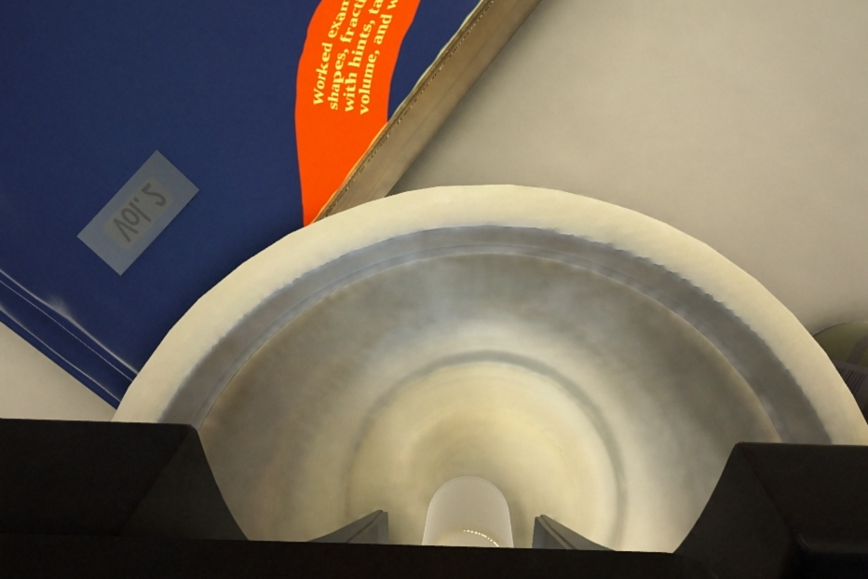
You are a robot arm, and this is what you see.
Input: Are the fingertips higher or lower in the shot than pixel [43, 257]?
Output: In the shot, the fingertips appear lower than pixel [43, 257].
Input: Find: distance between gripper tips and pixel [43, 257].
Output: I'd put it at 0.114 m.
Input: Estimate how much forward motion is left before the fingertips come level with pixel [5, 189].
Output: 0.016 m ahead.
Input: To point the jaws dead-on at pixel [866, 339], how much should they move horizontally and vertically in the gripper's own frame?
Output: Go 0.099 m to the right and 0.043 m up.
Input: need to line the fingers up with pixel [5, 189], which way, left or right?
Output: Hmm, left.
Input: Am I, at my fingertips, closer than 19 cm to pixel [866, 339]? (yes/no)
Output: yes
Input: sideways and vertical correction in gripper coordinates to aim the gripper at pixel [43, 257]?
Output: Aligning the claw with pixel [43, 257] in the tool frame takes 0.090 m to the left and 0.069 m up.
